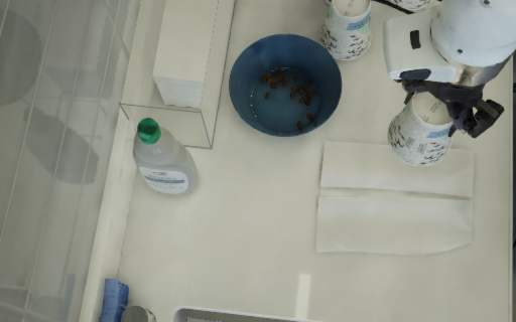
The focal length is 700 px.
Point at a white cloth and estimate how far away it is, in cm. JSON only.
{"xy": [436, 203], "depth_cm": 108.6}
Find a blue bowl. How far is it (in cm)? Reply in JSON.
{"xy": [284, 53], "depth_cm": 114.5}
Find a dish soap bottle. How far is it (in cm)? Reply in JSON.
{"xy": [168, 168], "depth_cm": 98.1}
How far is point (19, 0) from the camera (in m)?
0.661
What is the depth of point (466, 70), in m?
0.705
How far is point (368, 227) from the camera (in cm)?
108.0
